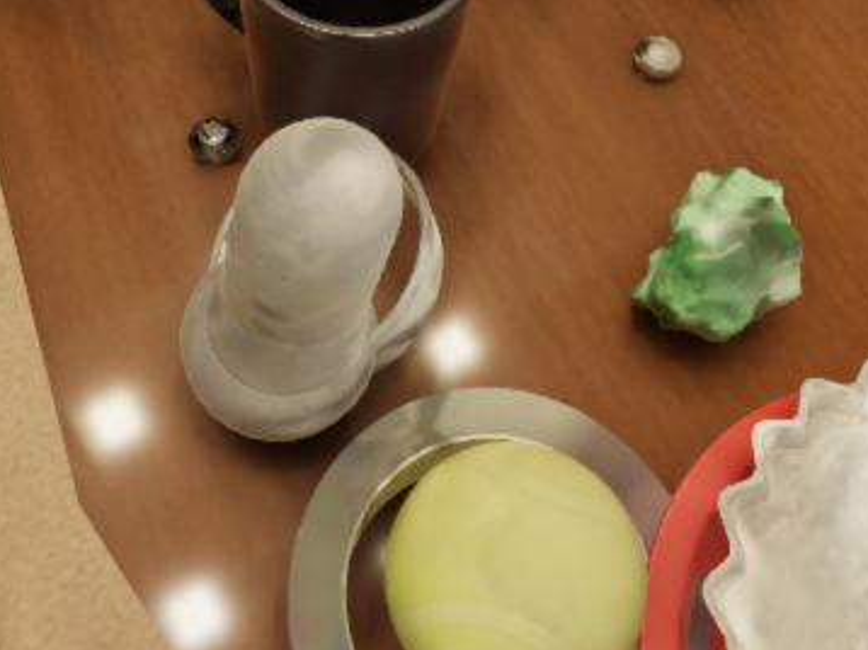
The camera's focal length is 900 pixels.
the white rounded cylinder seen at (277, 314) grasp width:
71 mm
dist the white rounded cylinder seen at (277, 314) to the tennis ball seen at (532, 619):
87 mm
